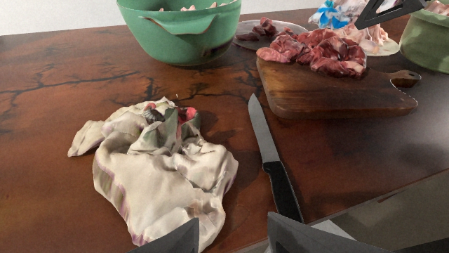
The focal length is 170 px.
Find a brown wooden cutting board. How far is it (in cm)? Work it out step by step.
Location: (363, 95)
Edge pixels: (263, 87), (403, 92)
Size in the image = √((403 - 263)² + (92 - 87)²) = 140 px
Physical size ≈ 26.3 cm
Depth = focal length · physical size / size in the image = 170 · 26.3 / 140 = 31.9 cm
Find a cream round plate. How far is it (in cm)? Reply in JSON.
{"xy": [390, 46], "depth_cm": 51.6}
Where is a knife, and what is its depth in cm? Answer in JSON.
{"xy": [269, 152], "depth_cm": 25.3}
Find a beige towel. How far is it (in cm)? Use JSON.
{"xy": [137, 169], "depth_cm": 18.1}
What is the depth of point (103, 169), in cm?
18.2
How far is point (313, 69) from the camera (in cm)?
37.8
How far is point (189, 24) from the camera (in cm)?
31.3
